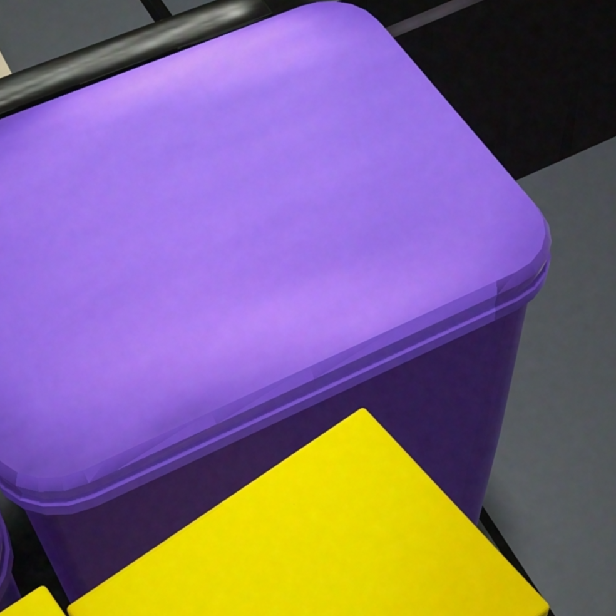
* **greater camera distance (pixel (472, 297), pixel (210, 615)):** pixel (472, 297)
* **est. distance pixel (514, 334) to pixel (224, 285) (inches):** 3.2
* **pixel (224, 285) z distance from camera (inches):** 12.6
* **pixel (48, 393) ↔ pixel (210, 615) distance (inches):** 3.1
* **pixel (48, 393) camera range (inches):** 11.9
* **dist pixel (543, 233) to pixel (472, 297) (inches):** 1.1
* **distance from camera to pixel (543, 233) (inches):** 12.9
